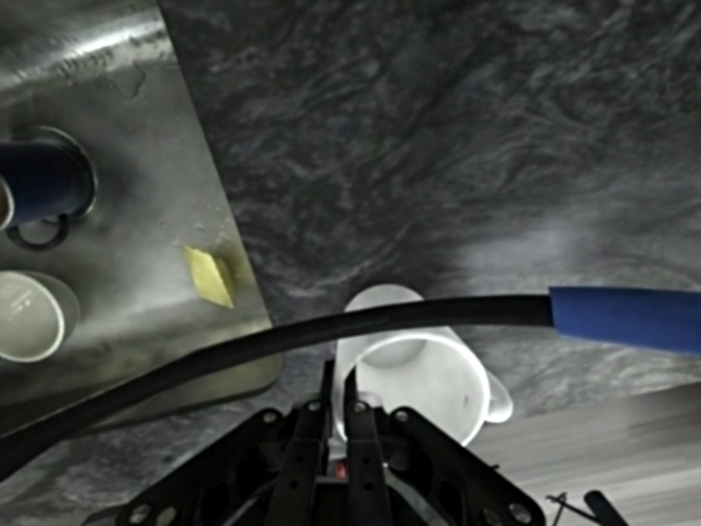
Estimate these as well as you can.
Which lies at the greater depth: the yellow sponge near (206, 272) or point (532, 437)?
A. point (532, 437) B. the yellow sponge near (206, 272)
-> A
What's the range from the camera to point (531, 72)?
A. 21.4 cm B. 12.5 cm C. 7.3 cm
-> A
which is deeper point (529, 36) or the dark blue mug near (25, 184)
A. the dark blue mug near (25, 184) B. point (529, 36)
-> A
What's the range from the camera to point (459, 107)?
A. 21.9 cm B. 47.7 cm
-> A
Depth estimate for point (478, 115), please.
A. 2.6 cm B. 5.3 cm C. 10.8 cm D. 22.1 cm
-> D
